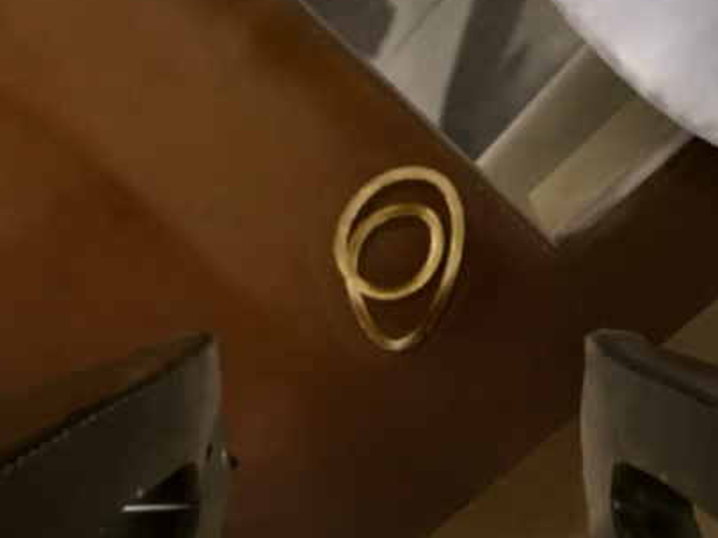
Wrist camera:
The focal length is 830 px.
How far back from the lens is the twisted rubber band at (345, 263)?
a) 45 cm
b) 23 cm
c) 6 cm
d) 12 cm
d

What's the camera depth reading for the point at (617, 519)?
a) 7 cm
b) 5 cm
a

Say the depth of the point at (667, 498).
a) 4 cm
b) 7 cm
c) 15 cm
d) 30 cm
b

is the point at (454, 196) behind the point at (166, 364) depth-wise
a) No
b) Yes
b

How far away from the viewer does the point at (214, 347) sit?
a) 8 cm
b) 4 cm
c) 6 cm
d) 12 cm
a

